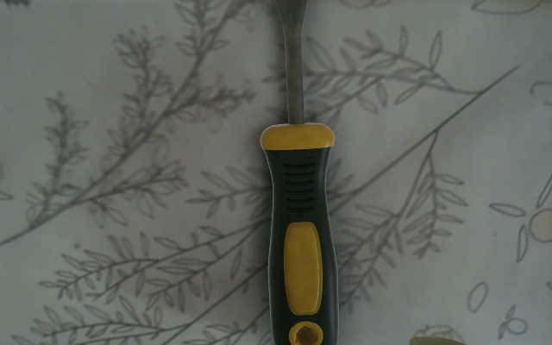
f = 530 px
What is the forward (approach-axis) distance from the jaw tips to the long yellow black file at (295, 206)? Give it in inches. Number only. 1.4
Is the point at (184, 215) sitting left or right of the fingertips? left
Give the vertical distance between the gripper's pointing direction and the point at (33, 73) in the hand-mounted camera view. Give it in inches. up: 1.5
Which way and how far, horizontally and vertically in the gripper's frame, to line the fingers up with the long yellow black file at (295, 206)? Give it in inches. right: 0.2 / up: 0.5
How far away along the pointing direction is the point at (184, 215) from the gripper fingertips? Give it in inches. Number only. 1.8
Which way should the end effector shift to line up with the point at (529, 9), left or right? right
